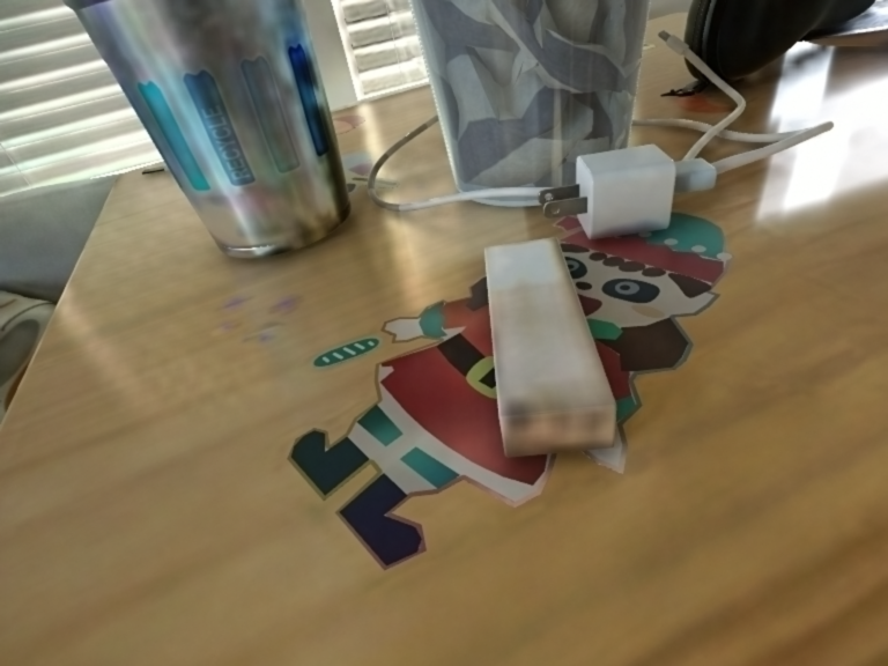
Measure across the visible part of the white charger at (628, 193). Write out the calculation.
Physical size ≈ 3.2 cm
Endpoints: (622, 149), (634, 233)
Size in the image = √((634 − 622)² + (233 − 149)²) = 85 px
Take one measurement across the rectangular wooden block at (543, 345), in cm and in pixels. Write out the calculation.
Physical size ≈ 2.4 cm
Endpoints: (493, 350), (594, 341)
Size in the image = √((594 − 493)² + (350 − 341)²) = 101 px
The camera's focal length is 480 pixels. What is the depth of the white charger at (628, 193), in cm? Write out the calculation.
Distance = focal length × physical size / size in the image = 480 × 3.2 / 85 = 18.1 cm
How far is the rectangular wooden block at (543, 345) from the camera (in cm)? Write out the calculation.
Distance = focal length × physical size / size in the image = 480 × 2.4 / 101 = 11.4 cm
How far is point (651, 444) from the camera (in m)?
0.108
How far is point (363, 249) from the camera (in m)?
0.211
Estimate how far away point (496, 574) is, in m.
0.091
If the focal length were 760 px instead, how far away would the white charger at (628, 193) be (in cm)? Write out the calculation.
Distance = focal length × physical size / size in the image = 760 × 3.2 / 85 = 28.6 cm
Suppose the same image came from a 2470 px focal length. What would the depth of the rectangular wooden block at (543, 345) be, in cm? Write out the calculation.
Distance = focal length × physical size / size in the image = 2470 × 2.4 / 101 = 58.7 cm
